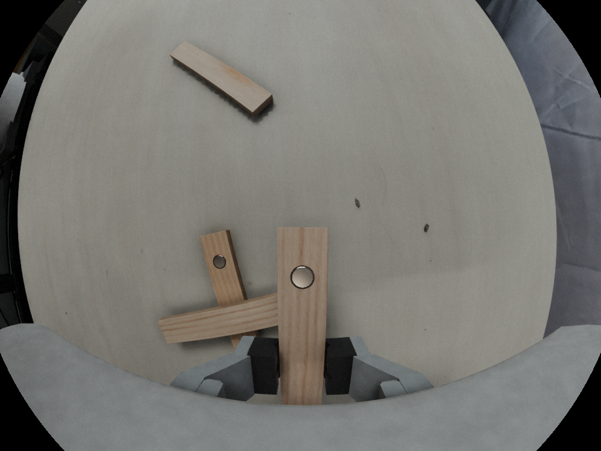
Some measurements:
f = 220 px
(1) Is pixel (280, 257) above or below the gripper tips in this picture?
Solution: Above
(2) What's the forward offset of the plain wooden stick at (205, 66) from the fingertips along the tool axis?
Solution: 4.0 centimetres
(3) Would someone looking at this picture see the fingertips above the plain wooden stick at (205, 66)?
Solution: No
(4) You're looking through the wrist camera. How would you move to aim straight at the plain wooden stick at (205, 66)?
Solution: Left 7.0 centimetres, up 16.8 centimetres
